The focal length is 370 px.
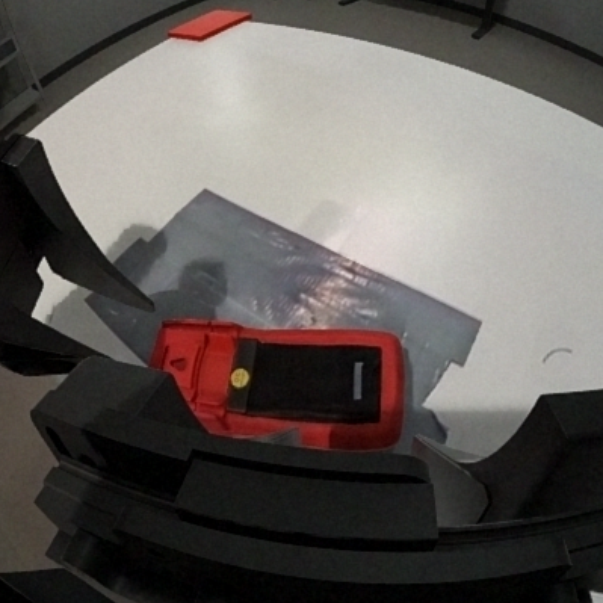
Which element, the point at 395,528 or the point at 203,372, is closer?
the point at 395,528

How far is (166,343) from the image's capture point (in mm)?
238

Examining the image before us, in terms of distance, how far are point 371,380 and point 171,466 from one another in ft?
0.596

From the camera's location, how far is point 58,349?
15.4 cm

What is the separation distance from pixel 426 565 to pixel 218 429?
0.206 metres

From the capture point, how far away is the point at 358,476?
3.9 centimetres

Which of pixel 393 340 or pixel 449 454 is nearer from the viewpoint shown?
pixel 449 454

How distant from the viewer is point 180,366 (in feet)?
0.762

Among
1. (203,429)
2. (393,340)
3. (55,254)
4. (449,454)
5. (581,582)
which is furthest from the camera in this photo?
(393,340)

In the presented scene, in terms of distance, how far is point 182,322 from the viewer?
0.241 m

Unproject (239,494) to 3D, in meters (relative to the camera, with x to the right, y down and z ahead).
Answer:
(-0.008, 0.022, 0.038)

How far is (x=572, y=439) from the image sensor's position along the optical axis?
0.127 ft

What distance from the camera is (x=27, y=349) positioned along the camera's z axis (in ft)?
0.533

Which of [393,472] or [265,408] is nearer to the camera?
[393,472]

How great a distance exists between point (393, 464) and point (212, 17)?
91.9cm

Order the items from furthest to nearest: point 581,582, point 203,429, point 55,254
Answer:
point 55,254, point 203,429, point 581,582

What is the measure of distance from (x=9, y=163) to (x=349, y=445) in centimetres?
22.6

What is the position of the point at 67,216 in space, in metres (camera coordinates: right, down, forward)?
(-0.124, -0.039, 0.163)

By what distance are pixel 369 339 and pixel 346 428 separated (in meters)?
0.058

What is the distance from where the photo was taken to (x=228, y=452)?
0.042 metres

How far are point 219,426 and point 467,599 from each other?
7.88 inches

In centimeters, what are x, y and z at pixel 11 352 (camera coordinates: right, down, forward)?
(-15.8, 3.3, 15.8)

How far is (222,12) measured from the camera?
0.658m
